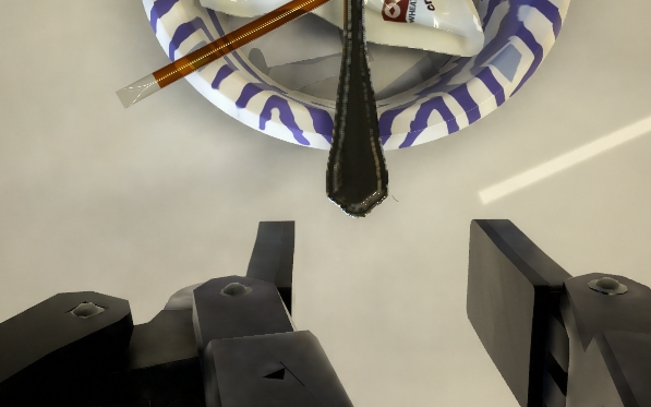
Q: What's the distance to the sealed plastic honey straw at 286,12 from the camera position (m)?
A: 0.217 metres, roughly.
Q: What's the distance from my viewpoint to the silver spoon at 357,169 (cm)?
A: It's 20.1 centimetres away.
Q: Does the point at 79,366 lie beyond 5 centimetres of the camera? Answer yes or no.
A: yes
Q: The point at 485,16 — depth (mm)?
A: The camera is 252 millimetres from the point at 485,16.
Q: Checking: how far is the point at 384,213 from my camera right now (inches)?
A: Depth: 9.7 inches.
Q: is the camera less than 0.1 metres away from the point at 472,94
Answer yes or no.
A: no
